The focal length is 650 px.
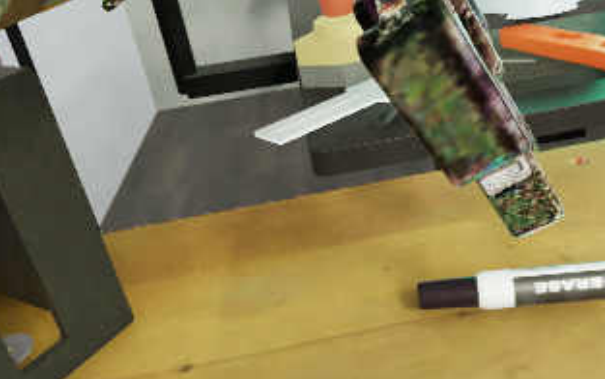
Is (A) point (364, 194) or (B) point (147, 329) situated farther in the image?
(A) point (364, 194)

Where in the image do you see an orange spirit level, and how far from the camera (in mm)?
[559,47], 608 mm

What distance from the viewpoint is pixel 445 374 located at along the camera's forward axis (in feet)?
0.866

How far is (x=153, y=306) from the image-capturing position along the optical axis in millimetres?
350

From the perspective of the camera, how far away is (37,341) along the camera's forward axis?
344mm

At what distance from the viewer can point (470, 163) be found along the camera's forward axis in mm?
193

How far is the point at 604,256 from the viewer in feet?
1.010

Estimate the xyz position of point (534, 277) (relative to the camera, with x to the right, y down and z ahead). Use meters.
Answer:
(0.103, 0.039, 0.279)

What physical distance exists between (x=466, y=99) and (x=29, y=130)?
7.32 inches

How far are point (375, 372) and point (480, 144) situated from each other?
0.126 m

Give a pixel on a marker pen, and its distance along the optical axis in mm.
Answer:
(522,292), 279 mm

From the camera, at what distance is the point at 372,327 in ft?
0.980

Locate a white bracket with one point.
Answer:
(308, 120)

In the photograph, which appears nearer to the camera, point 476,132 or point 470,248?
point 476,132

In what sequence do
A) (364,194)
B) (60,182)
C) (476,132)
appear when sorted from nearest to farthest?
(476,132) → (60,182) → (364,194)

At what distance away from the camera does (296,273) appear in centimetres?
34.9

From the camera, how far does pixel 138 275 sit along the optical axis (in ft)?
1.244

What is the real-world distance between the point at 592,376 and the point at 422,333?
7.4 centimetres

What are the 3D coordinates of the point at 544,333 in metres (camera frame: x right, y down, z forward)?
(0.105, 0.062, 0.271)

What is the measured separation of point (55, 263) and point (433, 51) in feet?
0.664
